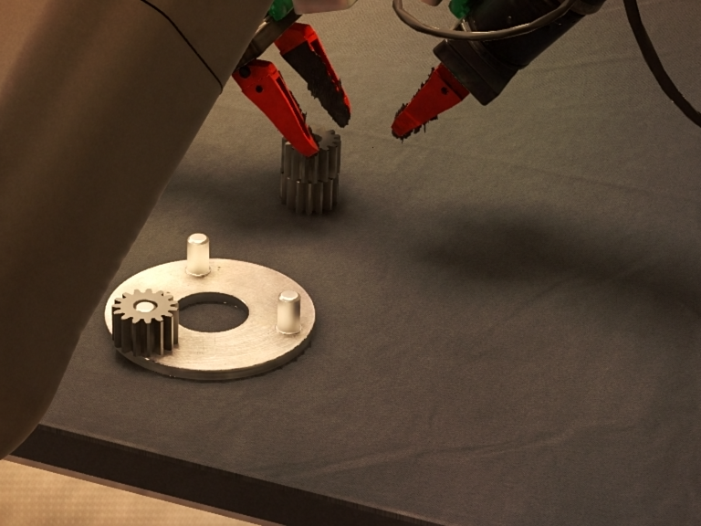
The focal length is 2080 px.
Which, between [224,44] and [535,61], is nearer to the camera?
[224,44]

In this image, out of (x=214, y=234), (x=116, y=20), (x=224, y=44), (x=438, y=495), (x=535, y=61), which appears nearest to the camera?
(x=116, y=20)

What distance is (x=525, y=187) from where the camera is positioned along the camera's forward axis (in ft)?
5.063

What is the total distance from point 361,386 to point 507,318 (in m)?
0.131

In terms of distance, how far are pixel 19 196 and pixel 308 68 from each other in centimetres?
68.7

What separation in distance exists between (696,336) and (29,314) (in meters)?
0.627

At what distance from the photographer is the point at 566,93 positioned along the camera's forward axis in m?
1.683

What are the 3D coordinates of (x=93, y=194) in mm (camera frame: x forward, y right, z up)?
(865, -107, 28)

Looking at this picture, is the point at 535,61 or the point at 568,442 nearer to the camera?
the point at 568,442

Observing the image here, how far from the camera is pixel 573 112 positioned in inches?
65.11

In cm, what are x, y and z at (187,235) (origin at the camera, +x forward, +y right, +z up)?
(146.3, -11.5, 2.0)

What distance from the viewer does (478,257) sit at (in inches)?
57.20

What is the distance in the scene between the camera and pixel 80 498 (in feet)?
8.742

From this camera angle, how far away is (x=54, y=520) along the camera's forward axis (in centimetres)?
262.2

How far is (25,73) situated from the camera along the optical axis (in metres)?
0.814

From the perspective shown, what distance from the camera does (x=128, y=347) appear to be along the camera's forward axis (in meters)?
1.315

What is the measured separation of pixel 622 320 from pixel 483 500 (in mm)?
229
